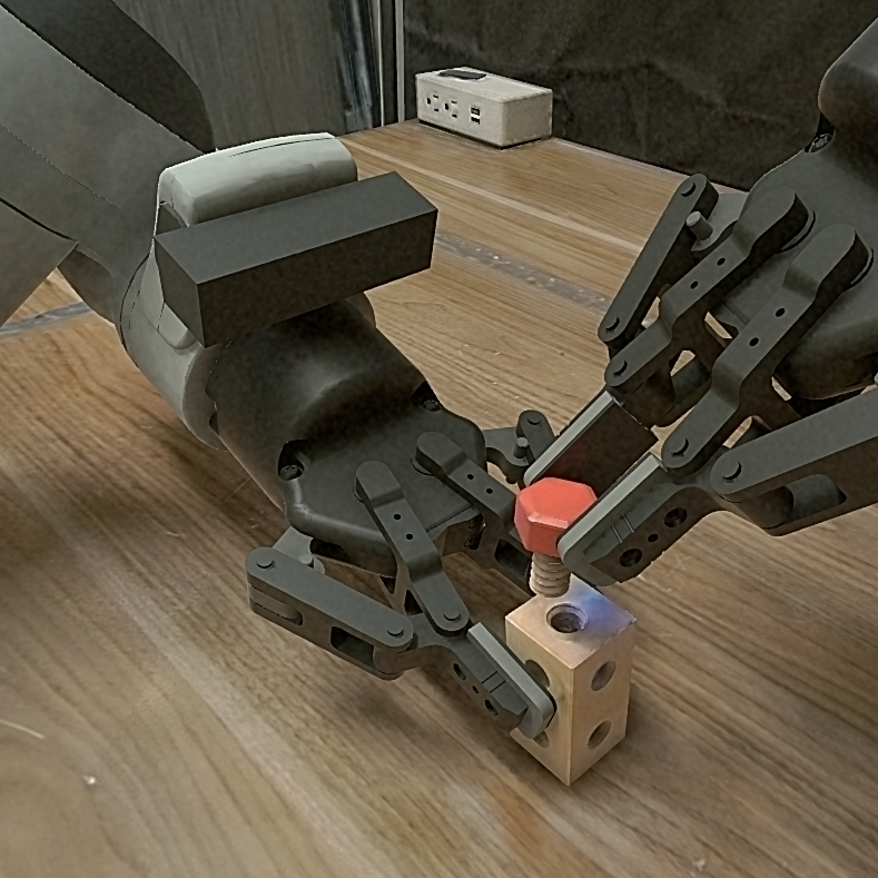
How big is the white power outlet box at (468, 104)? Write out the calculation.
Actual size ~ 15.4 cm
Opposite edges: (416, 90), (551, 126)
Size in the image = sqrt((551 - 416)**2 + (126 - 90)**2) = 140 px
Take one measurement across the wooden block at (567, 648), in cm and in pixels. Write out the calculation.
Actual size ~ 7.0 cm
Opposite edges: (555, 775), (575, 576)
Size in the image = sqrt((575 - 555)**2 + (775 - 576)**2) = 200 px
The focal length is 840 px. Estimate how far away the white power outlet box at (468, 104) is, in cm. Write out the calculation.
Depth = focal length * actual size / size in the image = 840 * 15.4 / 140 = 92.4 cm
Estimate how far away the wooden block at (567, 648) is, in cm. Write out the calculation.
Depth = focal length * actual size / size in the image = 840 * 7.0 / 200 = 29.4 cm
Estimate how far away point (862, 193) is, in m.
0.208
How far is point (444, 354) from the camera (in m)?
0.523
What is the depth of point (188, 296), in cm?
25.6
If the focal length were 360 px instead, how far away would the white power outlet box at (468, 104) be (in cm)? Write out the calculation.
Depth = focal length * actual size / size in the image = 360 * 15.4 / 140 = 39.6 cm
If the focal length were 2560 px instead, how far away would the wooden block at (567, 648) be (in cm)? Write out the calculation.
Depth = focal length * actual size / size in the image = 2560 * 7.0 / 200 = 89.6 cm
